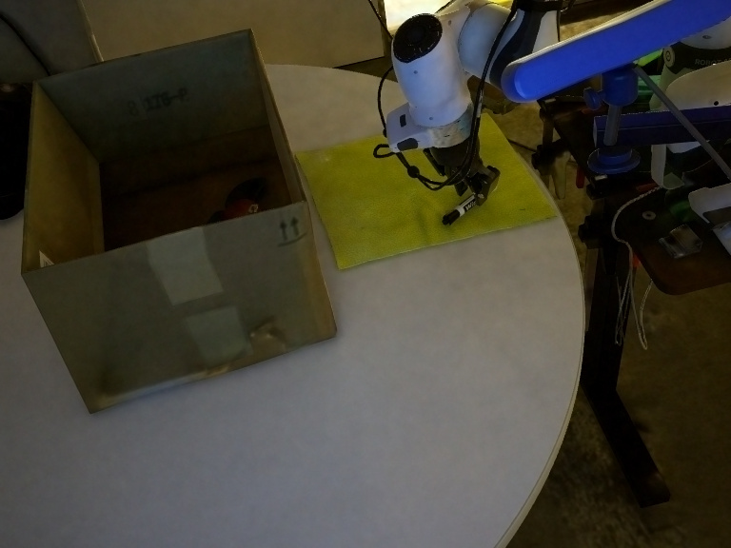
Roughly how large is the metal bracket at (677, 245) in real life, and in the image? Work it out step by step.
Actual size: about 4.6 cm
Endpoints: (668, 252), (695, 234)
Apparent size = sqrt((695 - 668)^2 + (252 - 234)^2) = 32 px
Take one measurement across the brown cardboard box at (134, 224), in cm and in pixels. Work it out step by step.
Actual size: about 37.3 cm
Endpoints: (22, 259), (299, 175)
Apparent size = sqrt((299 - 22)^2 + (259 - 175)^2) = 289 px
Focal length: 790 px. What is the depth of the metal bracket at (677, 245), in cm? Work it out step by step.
Distance from the camera = focal length * actual size / apparent size = 790 * 4.6 / 32 = 113.6 cm
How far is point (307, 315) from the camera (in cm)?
109.7
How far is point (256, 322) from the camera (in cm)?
107.8
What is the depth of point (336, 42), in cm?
297.2
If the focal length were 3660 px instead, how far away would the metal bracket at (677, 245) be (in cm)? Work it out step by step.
Distance from the camera = focal length * actual size / apparent size = 3660 * 4.6 / 32 = 526.1 cm
